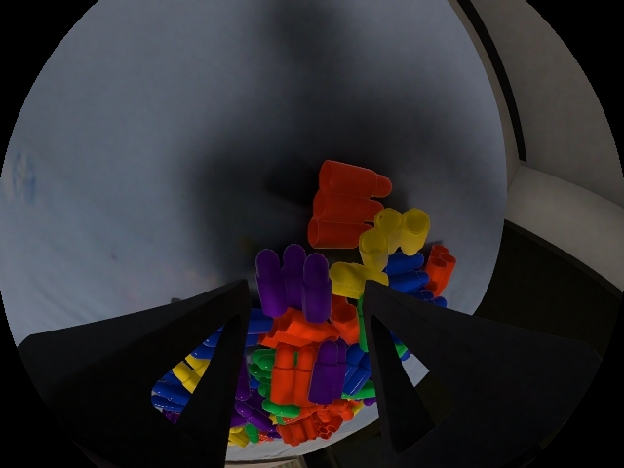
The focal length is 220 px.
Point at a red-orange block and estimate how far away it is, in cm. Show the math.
Position in the image: (345, 201)
Edge pixels: (341, 248), (358, 166)
Size in pixels = sqrt((358 - 341)^2 + (248 - 166)^2) = 84 px
Real size ≈ 4.1 cm
Distance from the camera = focal length * real size / size in pixels = 220 * 4.1 / 84 = 10.7 cm
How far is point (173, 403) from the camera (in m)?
0.12
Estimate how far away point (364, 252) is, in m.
0.10
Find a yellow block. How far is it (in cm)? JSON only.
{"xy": [405, 227], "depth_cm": 10.0}
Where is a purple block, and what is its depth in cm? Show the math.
Position in the image: (274, 283)
Edge pixels: (256, 283), (332, 283)
Size in pixels = 332 - 256 = 76 px
Real size ≈ 3.7 cm
Distance from the camera = focal length * real size / size in pixels = 220 * 3.7 / 76 = 10.7 cm
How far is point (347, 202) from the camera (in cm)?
9.9
